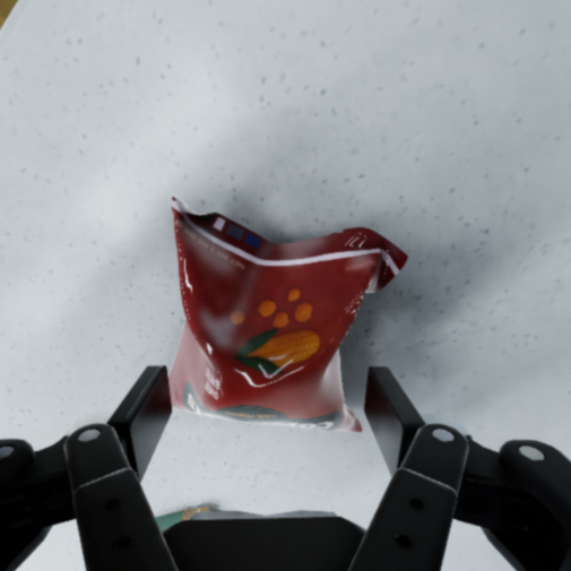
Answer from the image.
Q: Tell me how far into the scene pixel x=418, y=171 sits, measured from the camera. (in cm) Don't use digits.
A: Twenty-one centimetres
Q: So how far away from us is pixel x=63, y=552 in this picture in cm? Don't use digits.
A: Twenty-seven centimetres
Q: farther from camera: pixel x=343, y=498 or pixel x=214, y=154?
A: Pixel x=343, y=498
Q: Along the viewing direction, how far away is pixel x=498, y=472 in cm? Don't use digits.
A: Eight centimetres
